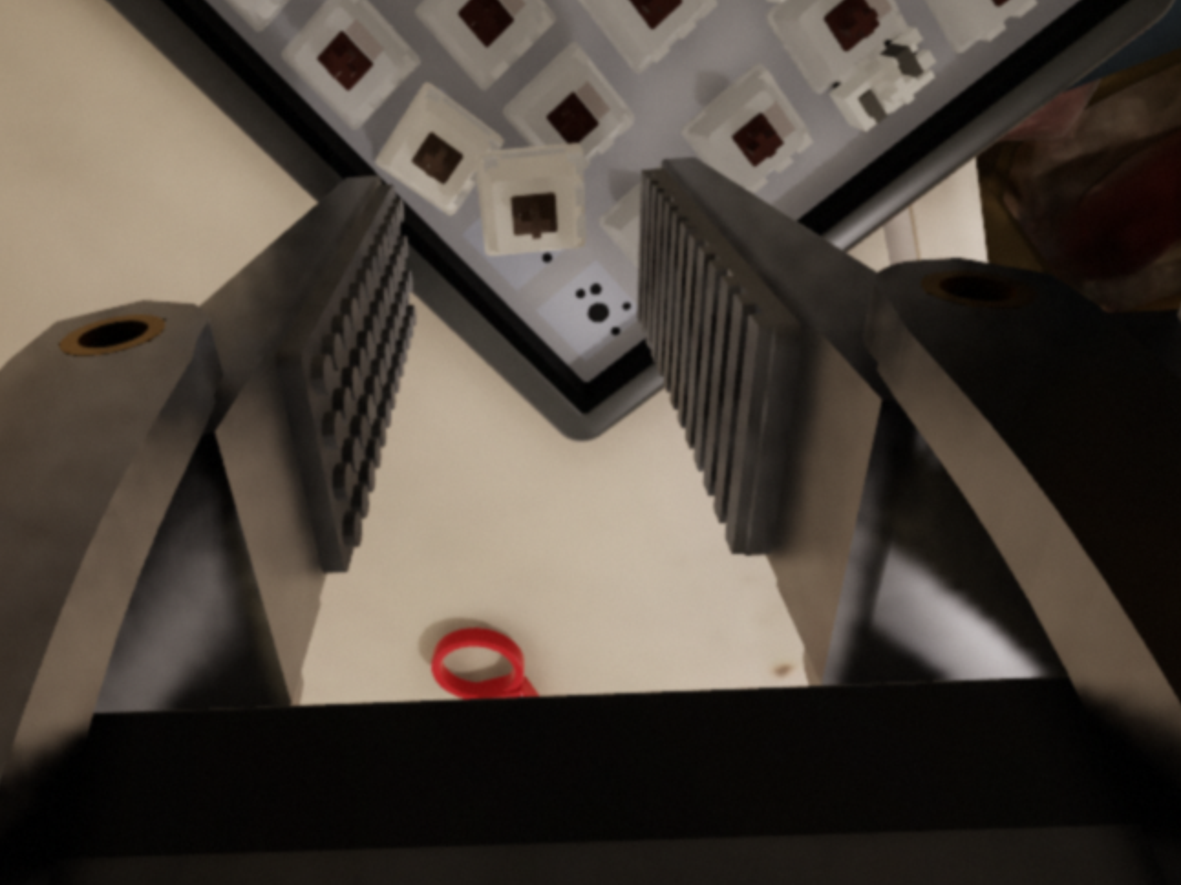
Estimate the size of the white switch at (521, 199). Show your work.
True span ≈ 1.5 cm
Edges: (479, 204), (584, 194)
Span in the image = √((584 - 479)² + (204 - 194)²) = 105 px
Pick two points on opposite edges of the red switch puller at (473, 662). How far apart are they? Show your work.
True span ≈ 2.6 cm
Edges: (431, 662), (524, 662)
Span in the image = 524 - 431 = 93 px
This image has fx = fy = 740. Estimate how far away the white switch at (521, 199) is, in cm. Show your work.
Depth = focal length × true span / span in the image = 740 × 1.5 / 105 = 10.6 cm
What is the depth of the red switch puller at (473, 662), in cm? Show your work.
Depth = focal length × true span / span in the image = 740 × 2.6 / 93 = 20.7 cm
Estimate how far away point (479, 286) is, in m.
0.128
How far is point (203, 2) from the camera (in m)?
0.108
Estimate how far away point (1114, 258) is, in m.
0.974
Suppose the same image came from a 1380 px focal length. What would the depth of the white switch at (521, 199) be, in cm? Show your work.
Depth = focal length × true span / span in the image = 1380 × 1.5 / 105 = 19.7 cm
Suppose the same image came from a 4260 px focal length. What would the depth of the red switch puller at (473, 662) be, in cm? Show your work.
Depth = focal length × true span / span in the image = 4260 × 2.6 / 93 = 119.1 cm
